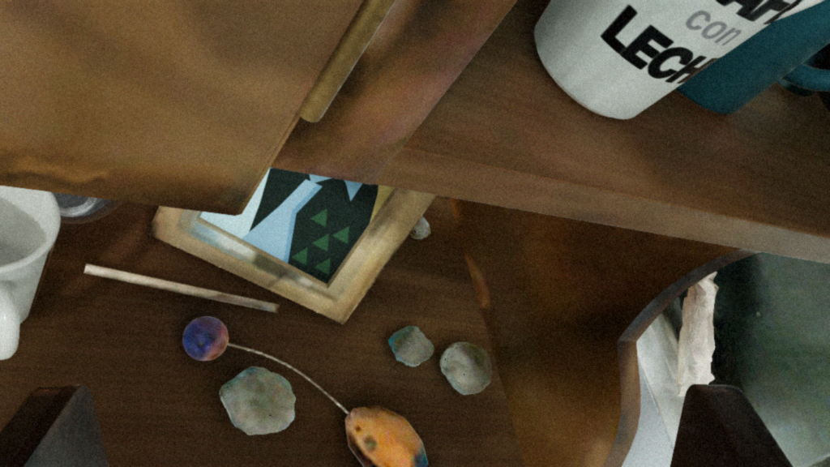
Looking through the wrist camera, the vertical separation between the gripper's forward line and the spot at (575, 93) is 6mm up.
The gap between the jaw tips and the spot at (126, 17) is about 77mm.
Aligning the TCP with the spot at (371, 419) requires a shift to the left.
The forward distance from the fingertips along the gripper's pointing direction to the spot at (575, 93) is 168mm.
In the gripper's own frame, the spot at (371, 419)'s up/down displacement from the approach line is 275mm down.
